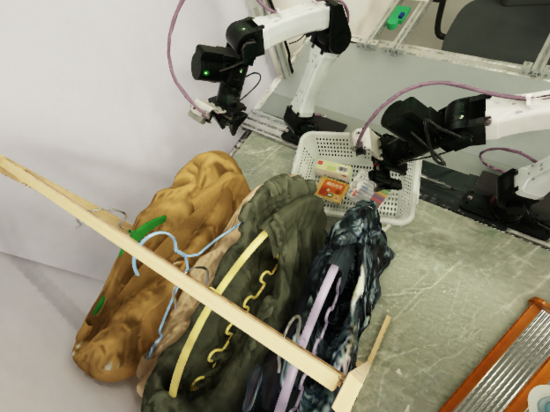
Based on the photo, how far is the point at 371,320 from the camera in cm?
77.4

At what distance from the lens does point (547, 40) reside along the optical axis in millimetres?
953

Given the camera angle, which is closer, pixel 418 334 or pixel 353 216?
pixel 353 216

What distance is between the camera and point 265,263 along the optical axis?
0.528m

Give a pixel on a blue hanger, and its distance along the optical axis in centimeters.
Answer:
(189, 255), 44.8 centimeters

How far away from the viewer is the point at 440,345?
71.1cm

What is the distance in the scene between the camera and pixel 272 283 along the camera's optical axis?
0.539 m

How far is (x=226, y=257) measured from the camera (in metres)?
0.474

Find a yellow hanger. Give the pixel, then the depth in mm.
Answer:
(177, 378), 411 mm

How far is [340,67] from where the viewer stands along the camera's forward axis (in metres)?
1.193

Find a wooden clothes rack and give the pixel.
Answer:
(130,246)

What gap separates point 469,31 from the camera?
4.673 ft

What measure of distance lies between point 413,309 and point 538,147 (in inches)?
22.72

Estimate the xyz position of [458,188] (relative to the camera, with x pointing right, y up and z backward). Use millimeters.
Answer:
(512, 48, -852)

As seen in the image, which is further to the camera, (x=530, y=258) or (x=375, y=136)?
(x=530, y=258)

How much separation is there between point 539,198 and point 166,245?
76.9cm

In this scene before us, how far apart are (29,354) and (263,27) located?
0.726 metres

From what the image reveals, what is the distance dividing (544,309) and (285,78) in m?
1.090

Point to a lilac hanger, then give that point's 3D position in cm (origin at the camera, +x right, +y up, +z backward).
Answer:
(327,283), at (6.5, -9.6, -38.3)

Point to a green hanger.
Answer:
[150, 227]

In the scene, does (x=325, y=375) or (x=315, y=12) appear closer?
(x=325, y=375)

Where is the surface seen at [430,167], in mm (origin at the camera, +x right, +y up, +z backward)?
(459, 113, -902)
